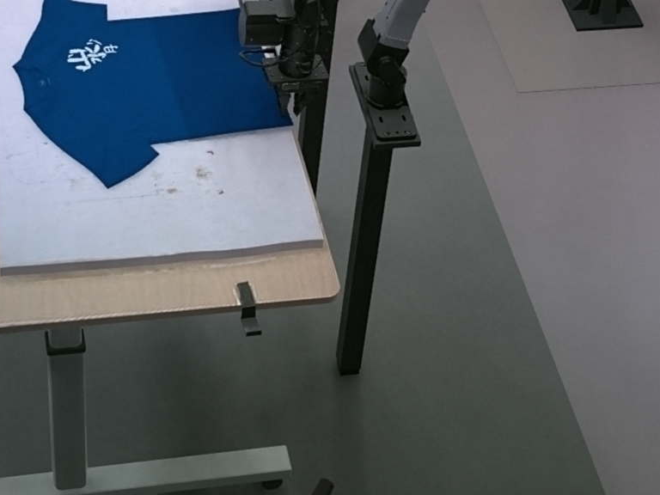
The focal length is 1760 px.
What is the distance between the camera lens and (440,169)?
12.984 ft

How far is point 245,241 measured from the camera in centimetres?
278.6

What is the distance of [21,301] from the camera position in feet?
8.80

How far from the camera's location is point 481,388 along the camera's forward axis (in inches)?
138.08

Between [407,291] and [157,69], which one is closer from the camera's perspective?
[157,69]

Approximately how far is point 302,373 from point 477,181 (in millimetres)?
709

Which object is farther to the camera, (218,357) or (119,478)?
(218,357)

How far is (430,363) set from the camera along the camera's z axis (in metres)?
3.54

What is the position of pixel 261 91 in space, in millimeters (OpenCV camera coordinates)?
(-118, -268, 3036)

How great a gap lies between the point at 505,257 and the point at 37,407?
3.467ft

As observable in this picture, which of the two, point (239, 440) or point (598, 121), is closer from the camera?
point (239, 440)

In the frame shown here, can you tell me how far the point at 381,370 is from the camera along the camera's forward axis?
3518mm

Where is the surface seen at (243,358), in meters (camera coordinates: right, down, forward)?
(-0.172, 0.221, 3.510)

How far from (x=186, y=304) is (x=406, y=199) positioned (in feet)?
4.09

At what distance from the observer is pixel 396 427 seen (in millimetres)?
3418

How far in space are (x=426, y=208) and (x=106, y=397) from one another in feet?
2.86

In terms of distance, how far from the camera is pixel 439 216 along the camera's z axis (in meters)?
3.85
